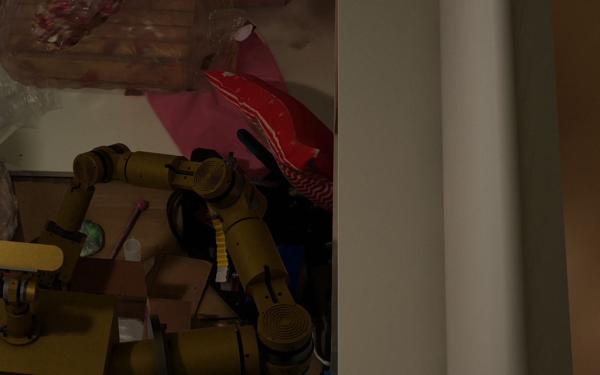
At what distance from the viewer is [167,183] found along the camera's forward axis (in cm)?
401.8

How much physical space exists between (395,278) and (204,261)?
33.35 inches

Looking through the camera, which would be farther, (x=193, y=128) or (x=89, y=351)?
(x=193, y=128)

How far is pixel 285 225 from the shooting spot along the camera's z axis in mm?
4435

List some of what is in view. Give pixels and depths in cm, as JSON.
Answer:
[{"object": "transparent plastic packaging", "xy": [223, 30], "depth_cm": 462.6}]

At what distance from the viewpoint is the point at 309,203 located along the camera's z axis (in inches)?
175.54

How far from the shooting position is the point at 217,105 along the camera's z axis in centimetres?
470.2

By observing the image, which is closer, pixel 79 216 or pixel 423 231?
pixel 423 231

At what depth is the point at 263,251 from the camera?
152.92 inches

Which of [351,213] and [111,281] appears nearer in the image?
[351,213]

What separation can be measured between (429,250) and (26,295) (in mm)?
683

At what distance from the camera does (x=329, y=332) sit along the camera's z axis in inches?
172.14

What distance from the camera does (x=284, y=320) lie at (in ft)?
12.52

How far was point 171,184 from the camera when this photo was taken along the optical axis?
13.191 ft

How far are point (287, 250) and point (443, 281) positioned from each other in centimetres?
70.0

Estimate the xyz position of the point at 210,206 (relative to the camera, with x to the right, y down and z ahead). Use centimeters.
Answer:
(-16.3, 3.5, 402.9)

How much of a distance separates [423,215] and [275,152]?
21.18 inches

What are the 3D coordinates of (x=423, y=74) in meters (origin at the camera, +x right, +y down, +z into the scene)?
(0.222, -0.203, 3.988)
